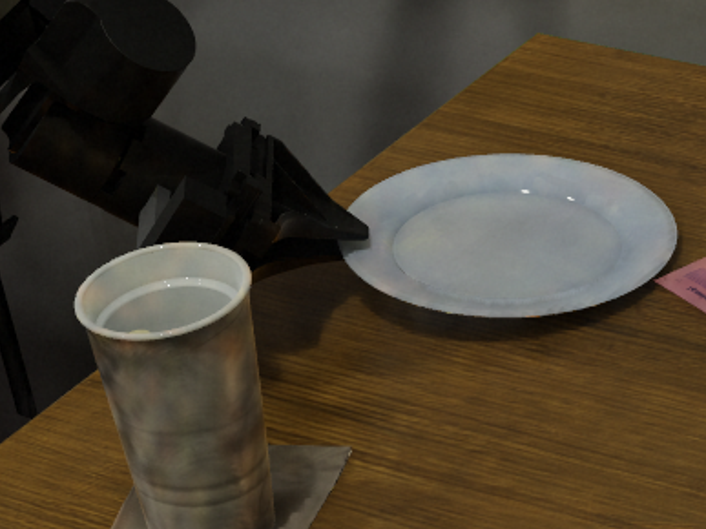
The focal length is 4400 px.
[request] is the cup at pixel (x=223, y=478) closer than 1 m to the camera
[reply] No.
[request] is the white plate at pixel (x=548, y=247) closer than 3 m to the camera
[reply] Yes.
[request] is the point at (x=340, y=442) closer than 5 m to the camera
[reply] Yes.
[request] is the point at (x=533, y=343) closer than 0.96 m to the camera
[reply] No.
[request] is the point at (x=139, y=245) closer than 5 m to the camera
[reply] Yes.
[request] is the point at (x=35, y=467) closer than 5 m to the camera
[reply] Yes.
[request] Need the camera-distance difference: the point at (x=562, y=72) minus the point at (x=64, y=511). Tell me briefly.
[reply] That's about 0.35 m.
